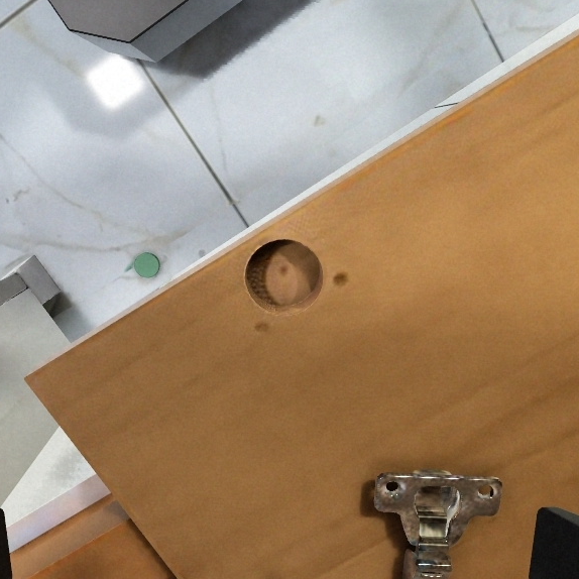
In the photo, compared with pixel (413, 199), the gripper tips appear lower.
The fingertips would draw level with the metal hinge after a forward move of 0.112 meters.
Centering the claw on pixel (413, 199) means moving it 0.048 meters right and 0.040 meters up.
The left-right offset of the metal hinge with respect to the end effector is 0.066 meters right.
